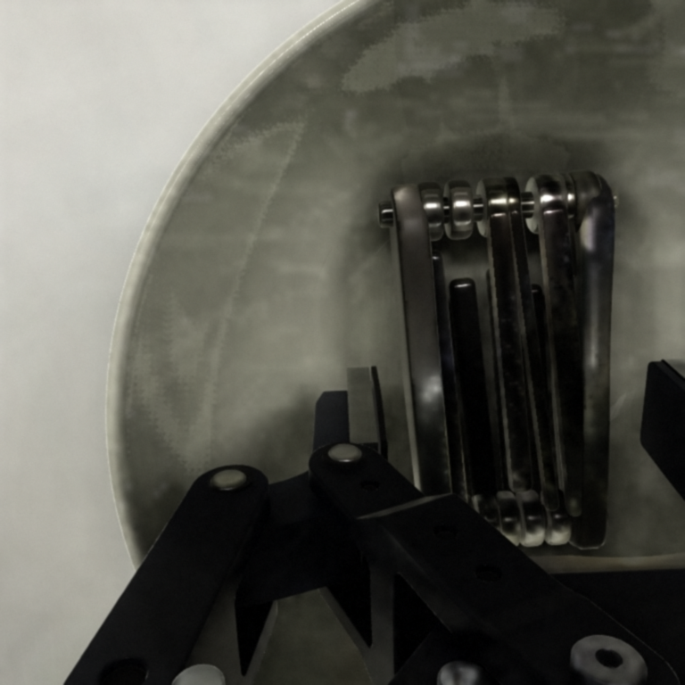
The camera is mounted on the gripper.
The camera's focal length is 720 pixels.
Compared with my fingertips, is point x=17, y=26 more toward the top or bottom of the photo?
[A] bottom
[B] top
[B] top
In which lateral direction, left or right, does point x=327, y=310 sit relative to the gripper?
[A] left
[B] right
[A] left
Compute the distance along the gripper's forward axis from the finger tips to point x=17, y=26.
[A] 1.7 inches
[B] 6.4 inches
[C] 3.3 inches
[A] 1.7 inches
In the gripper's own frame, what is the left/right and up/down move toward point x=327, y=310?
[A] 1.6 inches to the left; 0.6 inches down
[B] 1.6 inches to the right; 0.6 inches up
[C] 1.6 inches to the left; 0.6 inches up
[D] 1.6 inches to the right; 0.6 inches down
[C] 1.6 inches to the left; 0.6 inches up
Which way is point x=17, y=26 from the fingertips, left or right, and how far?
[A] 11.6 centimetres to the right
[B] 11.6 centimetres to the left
[B] 11.6 centimetres to the left
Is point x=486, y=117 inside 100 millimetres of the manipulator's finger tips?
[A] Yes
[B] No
[A] Yes
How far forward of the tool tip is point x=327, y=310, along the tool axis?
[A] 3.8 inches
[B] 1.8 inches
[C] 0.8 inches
[C] 0.8 inches
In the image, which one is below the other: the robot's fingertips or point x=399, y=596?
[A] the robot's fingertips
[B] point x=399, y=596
[B] point x=399, y=596
